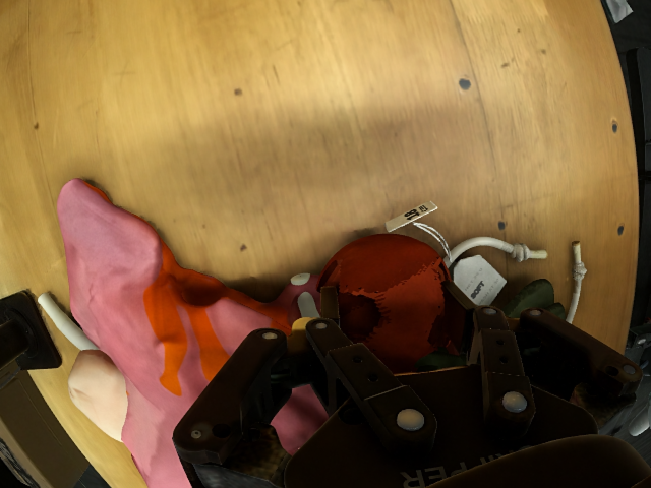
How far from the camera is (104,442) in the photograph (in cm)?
25.1

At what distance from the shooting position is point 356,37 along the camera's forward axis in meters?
0.164

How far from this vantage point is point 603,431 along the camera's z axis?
6.1cm

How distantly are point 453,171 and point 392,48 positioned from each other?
0.080m

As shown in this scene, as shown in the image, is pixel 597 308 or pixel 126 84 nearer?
pixel 126 84

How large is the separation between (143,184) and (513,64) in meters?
0.245

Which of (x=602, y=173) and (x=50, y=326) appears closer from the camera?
(x=602, y=173)

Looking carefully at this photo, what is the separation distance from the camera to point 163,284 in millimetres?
171

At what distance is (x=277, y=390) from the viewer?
11.1 centimetres

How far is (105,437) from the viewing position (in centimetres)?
24.8

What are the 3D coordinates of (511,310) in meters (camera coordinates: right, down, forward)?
(0.110, 0.040, 0.174)

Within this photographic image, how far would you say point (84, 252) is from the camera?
0.178 metres

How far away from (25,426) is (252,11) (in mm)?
835

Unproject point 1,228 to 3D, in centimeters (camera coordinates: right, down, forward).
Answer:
(-28.7, -1.4, 19.5)

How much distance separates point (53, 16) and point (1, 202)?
161mm

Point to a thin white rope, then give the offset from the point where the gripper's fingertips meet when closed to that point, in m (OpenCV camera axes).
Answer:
(518, 252), offset (0.090, -0.024, 0.019)

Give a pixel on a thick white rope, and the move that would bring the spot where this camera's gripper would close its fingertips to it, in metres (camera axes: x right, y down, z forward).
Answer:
(68, 323), offset (-0.232, 0.033, 0.033)

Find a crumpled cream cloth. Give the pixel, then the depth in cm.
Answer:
(101, 384), 17.8 cm

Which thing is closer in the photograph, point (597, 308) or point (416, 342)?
point (416, 342)

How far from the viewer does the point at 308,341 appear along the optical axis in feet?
0.388
